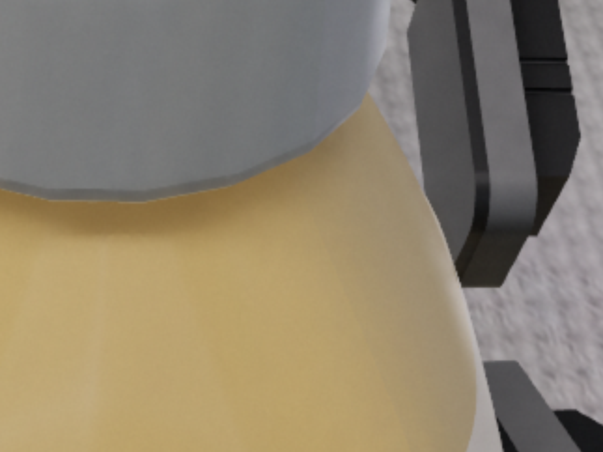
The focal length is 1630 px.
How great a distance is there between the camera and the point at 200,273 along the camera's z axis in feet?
0.321

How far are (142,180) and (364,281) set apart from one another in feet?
0.064

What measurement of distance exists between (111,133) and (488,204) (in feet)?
0.289

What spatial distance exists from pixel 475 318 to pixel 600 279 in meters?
0.037

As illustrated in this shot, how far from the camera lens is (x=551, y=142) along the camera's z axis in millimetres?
180

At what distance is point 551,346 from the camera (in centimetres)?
40.0

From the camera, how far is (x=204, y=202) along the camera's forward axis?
0.097 meters

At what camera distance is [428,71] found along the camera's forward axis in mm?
194

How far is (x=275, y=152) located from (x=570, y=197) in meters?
0.354

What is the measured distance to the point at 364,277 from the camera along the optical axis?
4.12 inches

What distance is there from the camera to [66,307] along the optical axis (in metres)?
0.097

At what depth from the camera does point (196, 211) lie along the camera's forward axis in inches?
3.82

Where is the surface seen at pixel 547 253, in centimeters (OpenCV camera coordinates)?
(6.3, 0.7, 42.4)

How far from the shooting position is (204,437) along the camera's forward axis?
10.0 cm

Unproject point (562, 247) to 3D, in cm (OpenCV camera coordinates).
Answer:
(6.7, 0.6, 42.6)

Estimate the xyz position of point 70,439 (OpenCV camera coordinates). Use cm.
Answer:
(-1.4, 1.3, 9.9)
